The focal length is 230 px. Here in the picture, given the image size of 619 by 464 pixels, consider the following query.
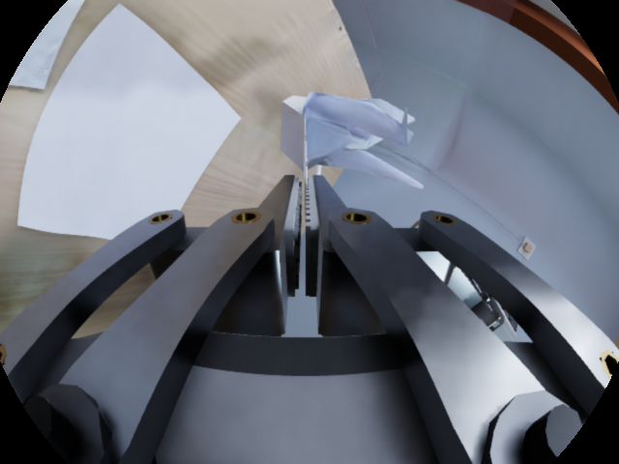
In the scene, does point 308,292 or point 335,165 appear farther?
point 335,165

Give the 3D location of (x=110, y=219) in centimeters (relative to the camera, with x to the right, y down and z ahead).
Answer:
(-21.6, -1.3, 18.6)

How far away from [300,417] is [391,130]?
120mm

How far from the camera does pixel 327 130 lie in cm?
11.6

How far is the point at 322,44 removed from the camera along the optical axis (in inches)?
10.62

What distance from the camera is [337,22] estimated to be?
0.827ft

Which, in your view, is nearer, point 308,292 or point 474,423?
point 474,423

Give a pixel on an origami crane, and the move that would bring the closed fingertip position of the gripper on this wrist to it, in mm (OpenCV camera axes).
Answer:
[334,143], offset (16, -35, 16)

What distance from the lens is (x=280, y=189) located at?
7.8cm

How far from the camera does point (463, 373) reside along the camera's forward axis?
1.4 cm

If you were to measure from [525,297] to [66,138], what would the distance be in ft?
0.85

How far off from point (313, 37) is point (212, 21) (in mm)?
163

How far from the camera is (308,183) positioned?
0.299ft

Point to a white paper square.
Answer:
(138, 104)

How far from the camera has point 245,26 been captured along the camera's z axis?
17.2 cm

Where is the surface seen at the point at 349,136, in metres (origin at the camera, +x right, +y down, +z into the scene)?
(0.021, -0.050, 0.113)

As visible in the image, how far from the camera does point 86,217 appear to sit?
0.515 ft

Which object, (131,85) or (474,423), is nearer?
(474,423)

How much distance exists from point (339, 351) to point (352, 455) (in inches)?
0.45
